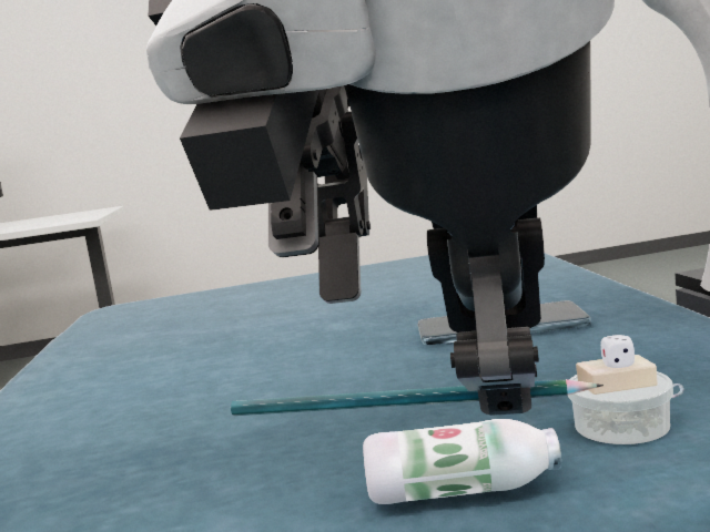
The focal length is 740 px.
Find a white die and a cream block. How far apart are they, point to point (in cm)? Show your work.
White die: pixel (615, 347), depth ≈ 46.3 cm
Cream block: pixel (630, 377), depth ≈ 46.4 cm
Offset in the image plane ≈ 2.1 cm
Depth offset = 46.4 − 46.3 = 0.1 cm
Distance = √(offset in the image plane² + depth offset²) = √(2.1² + 0.1²) = 2.1 cm
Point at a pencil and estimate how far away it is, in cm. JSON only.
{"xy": [408, 396], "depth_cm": 33.5}
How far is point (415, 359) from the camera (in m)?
0.679
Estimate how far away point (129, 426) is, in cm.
60.6
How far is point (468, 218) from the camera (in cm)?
22.2
